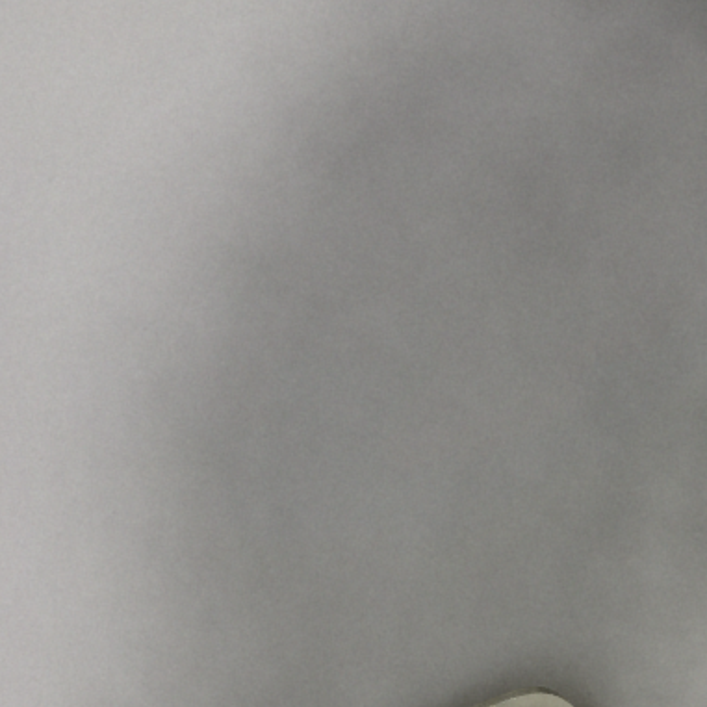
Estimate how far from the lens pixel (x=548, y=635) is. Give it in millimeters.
79
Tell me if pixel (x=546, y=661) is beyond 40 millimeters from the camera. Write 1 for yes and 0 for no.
1
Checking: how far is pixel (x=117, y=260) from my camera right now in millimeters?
106
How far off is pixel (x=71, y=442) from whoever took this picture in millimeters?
98
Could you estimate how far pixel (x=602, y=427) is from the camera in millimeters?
87
